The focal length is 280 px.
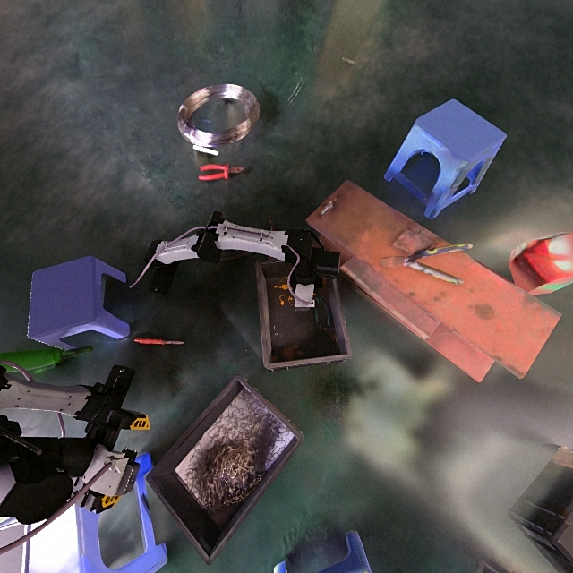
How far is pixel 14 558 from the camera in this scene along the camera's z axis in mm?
513

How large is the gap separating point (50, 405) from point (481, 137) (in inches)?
54.69

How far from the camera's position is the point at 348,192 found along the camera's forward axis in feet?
2.937

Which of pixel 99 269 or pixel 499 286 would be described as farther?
pixel 99 269

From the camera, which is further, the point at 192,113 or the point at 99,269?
the point at 192,113

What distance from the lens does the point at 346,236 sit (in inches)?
32.70

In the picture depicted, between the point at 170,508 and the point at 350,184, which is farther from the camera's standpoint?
the point at 350,184

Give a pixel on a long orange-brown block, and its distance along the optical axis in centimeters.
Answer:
(486,298), 73.3 centimeters

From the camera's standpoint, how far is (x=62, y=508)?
34.3cm

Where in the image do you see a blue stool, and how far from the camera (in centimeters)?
(55, 303), 82.0 centimeters

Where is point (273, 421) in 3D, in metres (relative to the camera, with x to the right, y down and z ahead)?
(-0.038, 0.395, 0.807)

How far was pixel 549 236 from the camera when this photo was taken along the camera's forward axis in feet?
2.887

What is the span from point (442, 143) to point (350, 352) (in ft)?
2.367

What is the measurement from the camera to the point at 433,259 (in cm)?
78.6

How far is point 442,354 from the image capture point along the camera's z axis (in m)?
0.856

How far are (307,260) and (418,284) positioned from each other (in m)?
0.325

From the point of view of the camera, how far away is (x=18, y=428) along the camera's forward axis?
15.20 inches

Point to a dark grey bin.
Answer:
(196,520)

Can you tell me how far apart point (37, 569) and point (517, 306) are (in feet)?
3.888

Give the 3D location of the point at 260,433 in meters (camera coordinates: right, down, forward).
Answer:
(-0.076, 0.426, 0.798)
